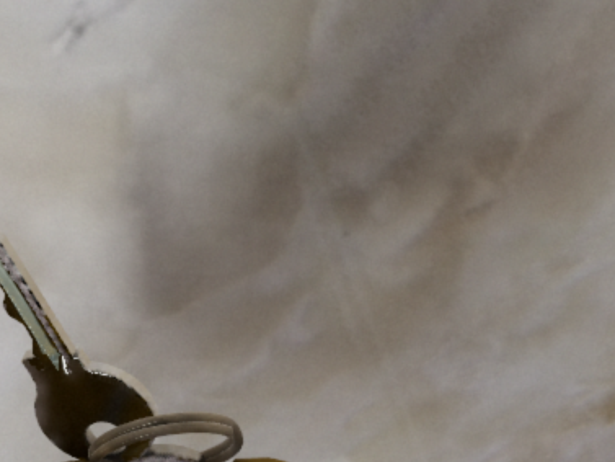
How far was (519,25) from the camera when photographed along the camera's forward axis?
11.5 cm

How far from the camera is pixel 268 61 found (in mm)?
109

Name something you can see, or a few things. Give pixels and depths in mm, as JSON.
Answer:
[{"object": "metal keys", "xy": [126, 457], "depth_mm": 86}]

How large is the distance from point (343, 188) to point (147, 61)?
0.039 meters

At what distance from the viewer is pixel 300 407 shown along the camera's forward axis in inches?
6.67

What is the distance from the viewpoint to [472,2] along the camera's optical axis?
111mm

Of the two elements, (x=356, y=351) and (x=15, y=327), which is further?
(x=356, y=351)

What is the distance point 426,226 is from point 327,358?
0.118 feet

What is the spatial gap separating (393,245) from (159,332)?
44 mm

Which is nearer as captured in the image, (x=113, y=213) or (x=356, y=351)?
(x=113, y=213)

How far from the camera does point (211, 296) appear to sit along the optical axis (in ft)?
0.458

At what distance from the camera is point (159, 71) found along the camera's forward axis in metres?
0.106

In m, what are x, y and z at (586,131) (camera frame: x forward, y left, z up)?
(0.133, -0.043, 0.016)

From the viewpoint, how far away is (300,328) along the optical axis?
15.1 centimetres

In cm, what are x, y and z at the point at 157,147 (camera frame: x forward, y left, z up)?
(11.4, 2.2, 1.2)

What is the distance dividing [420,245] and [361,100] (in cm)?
3.5

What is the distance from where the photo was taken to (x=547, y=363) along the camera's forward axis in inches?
7.00
